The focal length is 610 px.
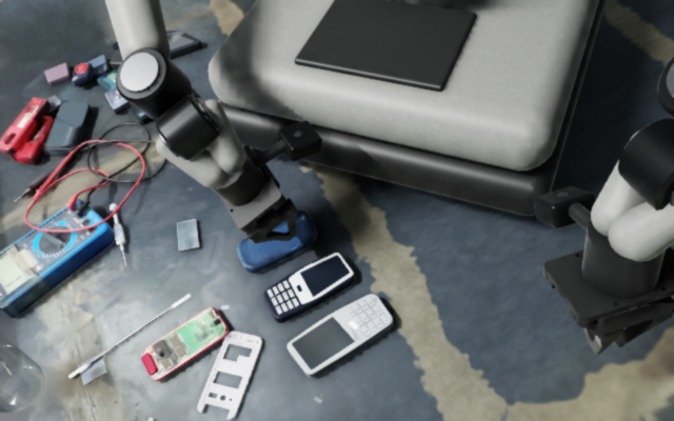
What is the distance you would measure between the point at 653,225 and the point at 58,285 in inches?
30.05

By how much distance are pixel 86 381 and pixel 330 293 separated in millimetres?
325

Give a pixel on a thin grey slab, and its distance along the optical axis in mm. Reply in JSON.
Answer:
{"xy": [184, 239], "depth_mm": 882}

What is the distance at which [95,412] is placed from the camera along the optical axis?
74.9 centimetres

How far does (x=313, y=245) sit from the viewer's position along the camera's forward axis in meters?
0.854

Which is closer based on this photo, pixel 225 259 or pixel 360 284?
pixel 360 284

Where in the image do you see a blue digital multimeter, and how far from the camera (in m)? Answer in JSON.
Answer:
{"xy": [22, 284], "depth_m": 0.838}

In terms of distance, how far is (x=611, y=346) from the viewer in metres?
0.716

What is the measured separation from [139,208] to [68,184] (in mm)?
144

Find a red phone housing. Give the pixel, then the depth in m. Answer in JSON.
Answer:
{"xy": [207, 327], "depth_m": 0.787}

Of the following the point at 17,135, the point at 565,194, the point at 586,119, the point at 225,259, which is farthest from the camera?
the point at 17,135

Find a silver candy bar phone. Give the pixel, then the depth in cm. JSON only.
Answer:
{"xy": [368, 311], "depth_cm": 76.5}

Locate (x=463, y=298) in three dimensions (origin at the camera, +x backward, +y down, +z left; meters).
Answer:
(-0.777, 0.111, -0.161)

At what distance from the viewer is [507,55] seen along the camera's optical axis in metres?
0.752

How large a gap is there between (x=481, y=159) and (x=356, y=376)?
0.985 feet

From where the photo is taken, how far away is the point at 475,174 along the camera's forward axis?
0.764 metres

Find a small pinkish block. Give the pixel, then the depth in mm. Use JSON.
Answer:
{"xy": [62, 76], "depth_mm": 1137}

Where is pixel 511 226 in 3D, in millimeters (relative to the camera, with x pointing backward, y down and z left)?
(-831, 22, -236)

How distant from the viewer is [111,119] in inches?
42.00

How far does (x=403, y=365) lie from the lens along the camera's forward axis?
734mm

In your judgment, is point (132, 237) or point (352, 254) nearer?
point (352, 254)

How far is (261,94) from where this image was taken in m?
0.811
